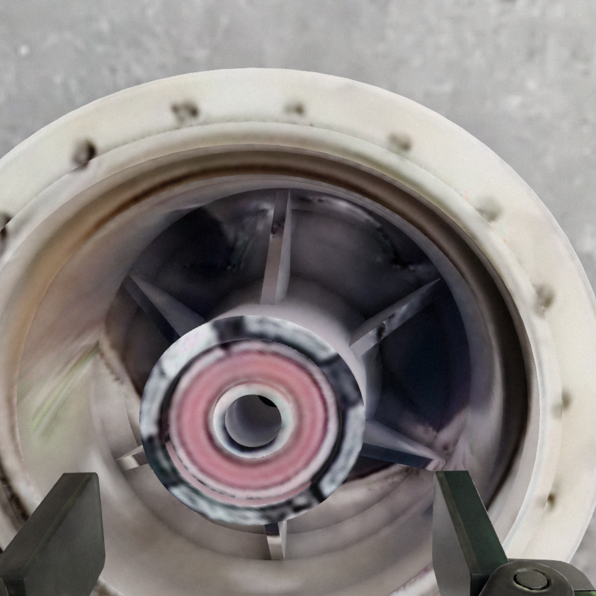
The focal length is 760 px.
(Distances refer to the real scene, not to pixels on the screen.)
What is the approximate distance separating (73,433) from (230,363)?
7.1cm

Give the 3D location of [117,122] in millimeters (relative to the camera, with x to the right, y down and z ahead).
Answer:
(-39, -38, 167)

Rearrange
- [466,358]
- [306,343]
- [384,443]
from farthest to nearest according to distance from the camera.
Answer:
[466,358], [384,443], [306,343]

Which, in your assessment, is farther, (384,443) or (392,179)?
(384,443)

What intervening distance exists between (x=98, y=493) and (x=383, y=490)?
110mm

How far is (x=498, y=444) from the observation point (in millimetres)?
183

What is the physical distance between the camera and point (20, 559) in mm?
121

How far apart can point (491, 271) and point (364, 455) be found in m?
0.06

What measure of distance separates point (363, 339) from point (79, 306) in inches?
2.99

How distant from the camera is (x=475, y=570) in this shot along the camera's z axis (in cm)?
11.5

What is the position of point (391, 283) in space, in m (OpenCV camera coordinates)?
(0.029, -0.005, 0.235)

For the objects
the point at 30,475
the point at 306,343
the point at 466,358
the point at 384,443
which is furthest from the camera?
the point at 466,358

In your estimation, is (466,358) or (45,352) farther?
(466,358)

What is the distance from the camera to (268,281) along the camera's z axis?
7.69 inches

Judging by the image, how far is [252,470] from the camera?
16.6 centimetres

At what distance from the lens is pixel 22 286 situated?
17.6 cm

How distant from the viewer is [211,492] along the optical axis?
0.543 ft

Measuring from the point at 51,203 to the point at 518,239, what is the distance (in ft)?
0.33

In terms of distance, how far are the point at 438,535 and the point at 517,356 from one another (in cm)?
5.2

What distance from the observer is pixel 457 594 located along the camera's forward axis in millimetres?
126

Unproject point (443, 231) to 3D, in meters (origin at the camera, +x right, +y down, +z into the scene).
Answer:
(0.034, -0.015, 0.177)

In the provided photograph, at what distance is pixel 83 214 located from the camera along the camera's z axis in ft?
0.57

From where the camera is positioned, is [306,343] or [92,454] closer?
[306,343]
